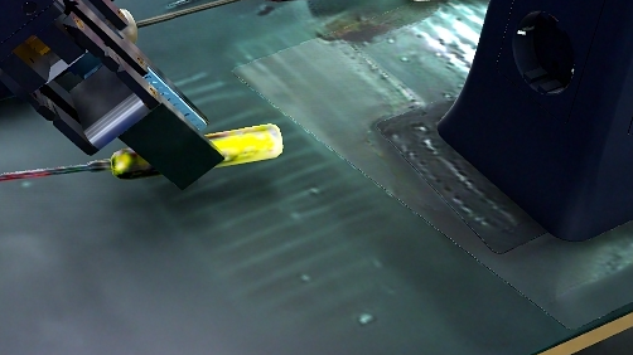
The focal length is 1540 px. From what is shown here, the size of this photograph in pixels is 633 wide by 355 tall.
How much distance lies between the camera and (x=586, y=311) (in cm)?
64.8

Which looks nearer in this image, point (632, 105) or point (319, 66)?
point (632, 105)

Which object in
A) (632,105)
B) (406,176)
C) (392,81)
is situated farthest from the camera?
(392,81)

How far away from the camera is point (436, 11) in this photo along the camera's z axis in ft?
2.67

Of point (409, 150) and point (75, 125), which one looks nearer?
point (75, 125)

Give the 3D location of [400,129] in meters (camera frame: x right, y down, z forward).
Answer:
(0.040, -0.023, 0.729)

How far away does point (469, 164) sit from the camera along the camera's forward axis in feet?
2.35

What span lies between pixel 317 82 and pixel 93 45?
0.20 metres

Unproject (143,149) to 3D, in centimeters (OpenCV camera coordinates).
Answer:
(-7.1, -1.2, 63.5)

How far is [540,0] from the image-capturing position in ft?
2.16

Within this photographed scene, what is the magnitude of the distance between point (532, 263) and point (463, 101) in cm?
9.2

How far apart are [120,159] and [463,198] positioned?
0.510 ft

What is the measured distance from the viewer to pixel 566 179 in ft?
2.21

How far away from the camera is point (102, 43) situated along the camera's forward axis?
573 millimetres

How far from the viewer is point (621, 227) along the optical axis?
2.276 ft

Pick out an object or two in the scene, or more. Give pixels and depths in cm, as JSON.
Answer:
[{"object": "yellow screwdriver", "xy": [124, 160], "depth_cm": 65.4}]

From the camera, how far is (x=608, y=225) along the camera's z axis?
68.9cm

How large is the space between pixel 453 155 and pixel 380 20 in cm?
11.2
